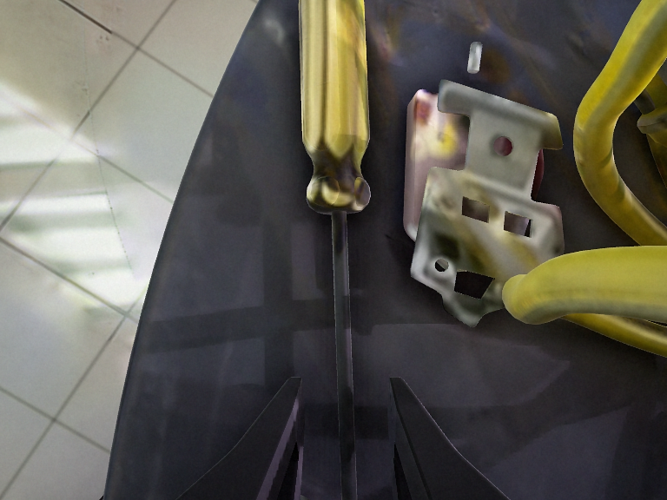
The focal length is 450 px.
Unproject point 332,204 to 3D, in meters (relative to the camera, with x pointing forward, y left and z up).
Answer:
(0.113, 0.000, 0.012)

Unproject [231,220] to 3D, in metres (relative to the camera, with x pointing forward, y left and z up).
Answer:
(0.125, 0.029, 0.008)

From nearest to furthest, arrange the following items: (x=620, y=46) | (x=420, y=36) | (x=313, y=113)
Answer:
(x=620, y=46) < (x=313, y=113) < (x=420, y=36)

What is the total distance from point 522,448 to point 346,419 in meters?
0.06

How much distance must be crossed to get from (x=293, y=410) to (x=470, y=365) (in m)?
0.06

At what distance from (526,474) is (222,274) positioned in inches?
4.10

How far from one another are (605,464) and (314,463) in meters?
0.09

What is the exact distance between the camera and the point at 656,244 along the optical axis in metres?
0.13

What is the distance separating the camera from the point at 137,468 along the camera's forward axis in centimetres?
11.6

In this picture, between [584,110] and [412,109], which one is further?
[412,109]

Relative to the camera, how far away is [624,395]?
5.31 inches

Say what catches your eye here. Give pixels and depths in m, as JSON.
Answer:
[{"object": "yellow screwdriver", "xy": [342, 125], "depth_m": 0.112}]

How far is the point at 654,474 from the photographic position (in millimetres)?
134

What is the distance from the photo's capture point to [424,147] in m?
0.12

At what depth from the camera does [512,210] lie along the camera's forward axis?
11.5 centimetres

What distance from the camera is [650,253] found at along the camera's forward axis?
0.159 feet

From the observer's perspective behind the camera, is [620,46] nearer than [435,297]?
Yes

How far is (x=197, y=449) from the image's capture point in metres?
0.12
